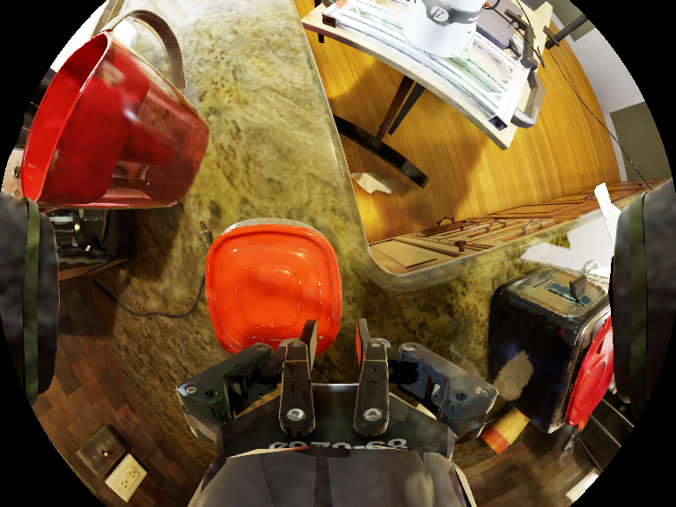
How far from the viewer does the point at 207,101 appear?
30.3 cm

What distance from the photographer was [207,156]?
315mm

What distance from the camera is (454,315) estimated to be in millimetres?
345

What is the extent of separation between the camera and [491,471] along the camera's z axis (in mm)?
355

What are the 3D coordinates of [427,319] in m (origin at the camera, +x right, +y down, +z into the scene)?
(0.141, 0.103, 0.345)

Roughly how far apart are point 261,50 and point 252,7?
16.2cm

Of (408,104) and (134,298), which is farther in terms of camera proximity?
(408,104)

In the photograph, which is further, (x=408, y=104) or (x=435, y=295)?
(x=408, y=104)

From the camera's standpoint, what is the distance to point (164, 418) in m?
0.38

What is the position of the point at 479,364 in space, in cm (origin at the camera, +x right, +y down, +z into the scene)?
(26.7, 21.0, 35.7)

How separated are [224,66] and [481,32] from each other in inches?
25.11

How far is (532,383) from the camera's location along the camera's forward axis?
8.88 inches

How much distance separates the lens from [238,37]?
0.29 m

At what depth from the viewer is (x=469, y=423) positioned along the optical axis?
0.07m

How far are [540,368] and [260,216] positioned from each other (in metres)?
0.46

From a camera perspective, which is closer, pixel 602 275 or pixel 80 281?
pixel 602 275

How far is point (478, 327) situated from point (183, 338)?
528mm

